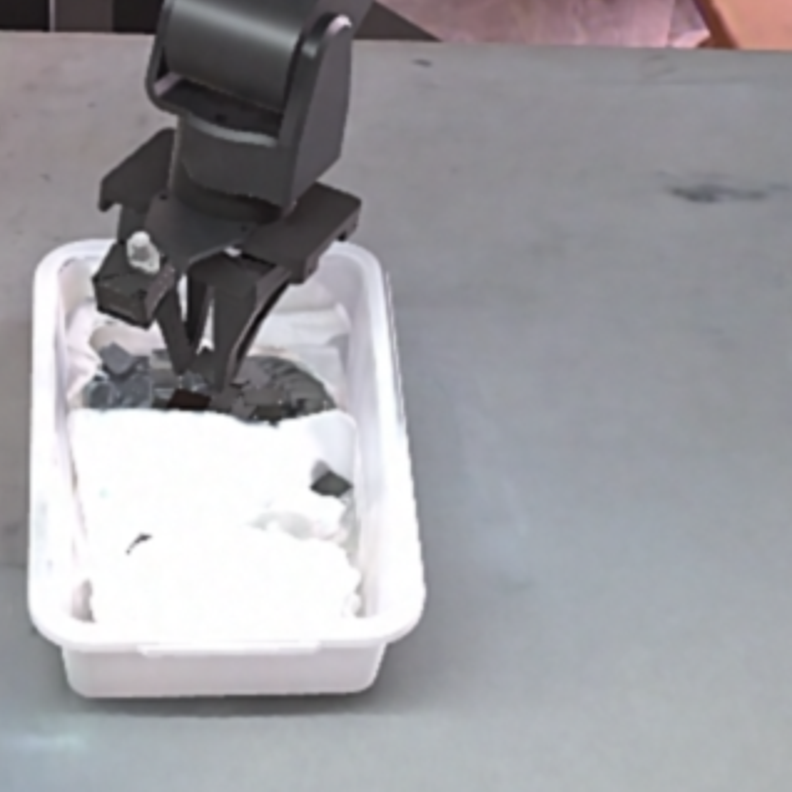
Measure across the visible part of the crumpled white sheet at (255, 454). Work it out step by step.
Real size ≈ 12.9 cm
Endpoints: (75, 460), (356, 452)
Size in pixels = √((356 − 75)² + (460 − 452)²) = 281 px
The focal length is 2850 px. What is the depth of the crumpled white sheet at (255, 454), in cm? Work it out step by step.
Distance = focal length × real size / size in pixels = 2850 × 12.9 / 281 = 130.8 cm
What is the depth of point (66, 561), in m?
1.235
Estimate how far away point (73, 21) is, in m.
2.400
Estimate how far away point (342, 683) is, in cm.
121.6
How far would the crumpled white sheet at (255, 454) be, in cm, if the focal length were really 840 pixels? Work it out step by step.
Distance = focal length × real size / size in pixels = 840 × 12.9 / 281 = 38.6 cm
